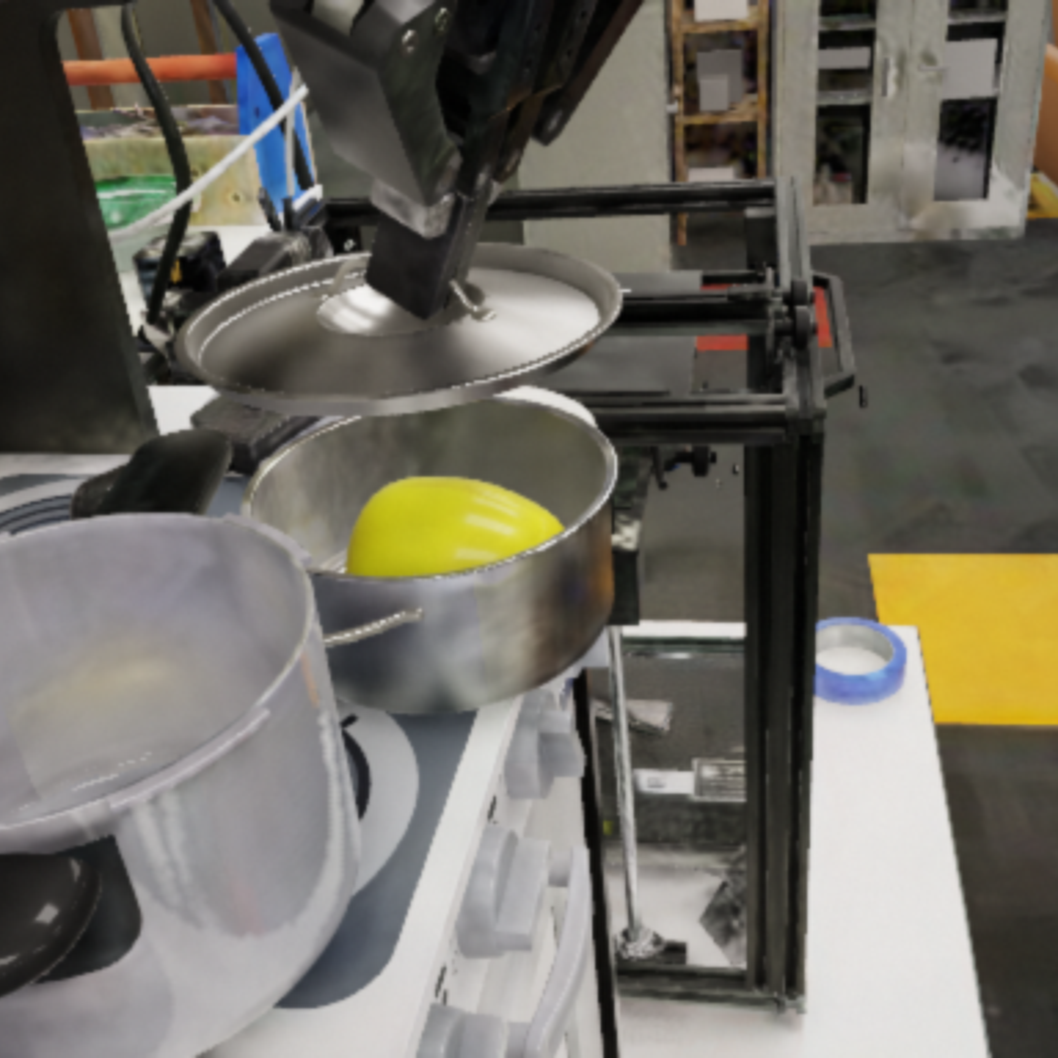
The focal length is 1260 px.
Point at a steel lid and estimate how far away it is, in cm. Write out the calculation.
Location: (340, 365)
Endpoints: (173, 346), (616, 316)
Size in the image = sqrt((616 - 173)^2 + (346 - 316)^2) = 444 px
Actual size ≈ 11.6 cm
Depth = focal length * actual size / size in the image = 1260 * 11.6 / 444 = 32.9 cm
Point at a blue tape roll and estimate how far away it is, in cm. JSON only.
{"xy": [825, 632], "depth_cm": 124.2}
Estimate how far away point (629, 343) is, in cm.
86.2
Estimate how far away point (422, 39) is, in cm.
24.1
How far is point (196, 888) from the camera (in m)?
0.262
